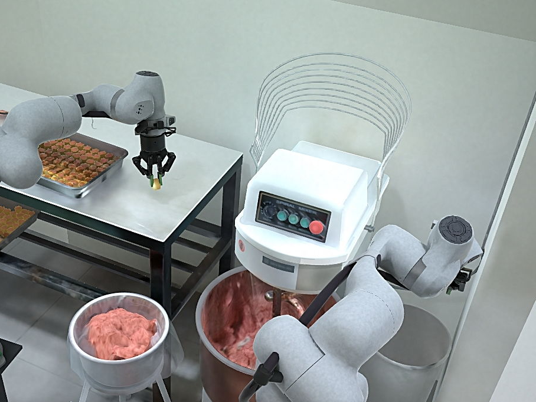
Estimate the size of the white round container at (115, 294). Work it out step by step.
Physical span ~ 29.9 cm
Edge pixels: (69, 336), (168, 319)
Span in the image = sqrt((168 - 69)**2 + (336 - 319)**2) = 100 px
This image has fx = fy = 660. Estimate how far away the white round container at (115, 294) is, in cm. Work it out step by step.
Distance = focal length * physical span / span in the image = 660 * 29.9 / 100 = 197.3 cm
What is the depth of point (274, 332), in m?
1.15
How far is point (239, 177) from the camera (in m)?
2.48
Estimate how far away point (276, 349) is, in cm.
114.0
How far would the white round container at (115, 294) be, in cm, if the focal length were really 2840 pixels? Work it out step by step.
Distance = focal length * physical span / span in the image = 2840 * 29.9 / 100 = 849.2 cm
